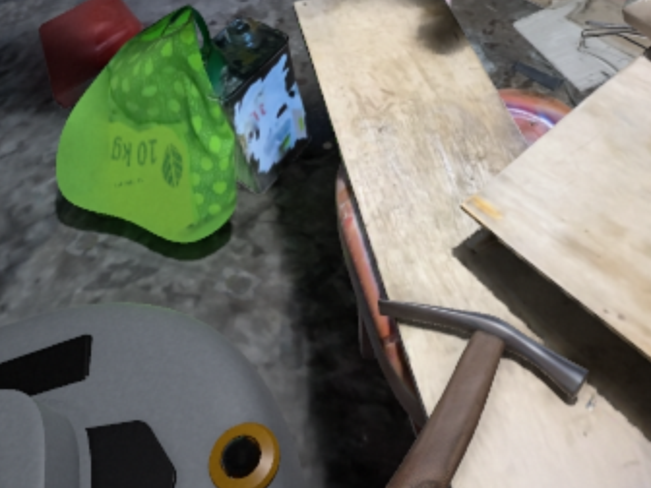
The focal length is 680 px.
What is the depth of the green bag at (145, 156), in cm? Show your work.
True size ≈ 33.6 cm
Opposite edges: (140, 31), (149, 230)
Apparent size = √((149 − 140)² + (230 − 31)²) = 199 px
Distance = focal length × true size / apparent size = 680 × 33.6 / 199 = 114.8 cm
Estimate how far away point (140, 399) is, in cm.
73.0
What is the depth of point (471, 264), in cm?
55.6
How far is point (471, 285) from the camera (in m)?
0.543
